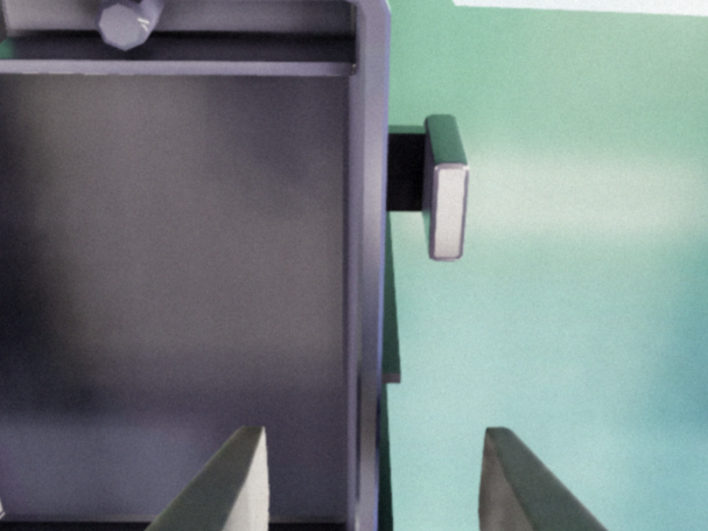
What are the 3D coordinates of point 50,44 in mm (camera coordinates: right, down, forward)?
(-30, -22, 92)

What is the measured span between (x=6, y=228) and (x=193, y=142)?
0.036 meters

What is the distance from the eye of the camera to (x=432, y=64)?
0.139m

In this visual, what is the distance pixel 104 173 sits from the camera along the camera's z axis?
146 millimetres

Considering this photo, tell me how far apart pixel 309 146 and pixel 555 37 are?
4.1 cm

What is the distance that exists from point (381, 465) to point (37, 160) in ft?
0.237

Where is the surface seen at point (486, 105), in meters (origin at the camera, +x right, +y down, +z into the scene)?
(0.021, -0.025, 0.142)

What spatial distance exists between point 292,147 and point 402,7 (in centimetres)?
2.7

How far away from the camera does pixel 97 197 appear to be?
0.486 ft

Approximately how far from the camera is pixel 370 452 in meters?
0.104

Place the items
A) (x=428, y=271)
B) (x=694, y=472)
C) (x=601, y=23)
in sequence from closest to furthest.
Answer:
(x=601, y=23)
(x=428, y=271)
(x=694, y=472)

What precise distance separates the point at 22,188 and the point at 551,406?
10.2 centimetres

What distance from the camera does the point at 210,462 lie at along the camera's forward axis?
3.94 inches

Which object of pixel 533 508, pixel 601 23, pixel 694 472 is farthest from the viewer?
pixel 694 472

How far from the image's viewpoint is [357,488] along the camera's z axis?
0.108m

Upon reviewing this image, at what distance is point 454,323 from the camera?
163 millimetres

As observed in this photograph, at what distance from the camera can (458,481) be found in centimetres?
18.2

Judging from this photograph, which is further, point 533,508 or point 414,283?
point 414,283

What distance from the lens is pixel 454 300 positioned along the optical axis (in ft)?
0.526

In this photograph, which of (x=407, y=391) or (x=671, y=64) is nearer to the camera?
(x=671, y=64)

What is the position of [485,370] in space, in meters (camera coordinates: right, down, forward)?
(0.024, 0.019, 0.168)

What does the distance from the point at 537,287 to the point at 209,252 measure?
0.187 ft
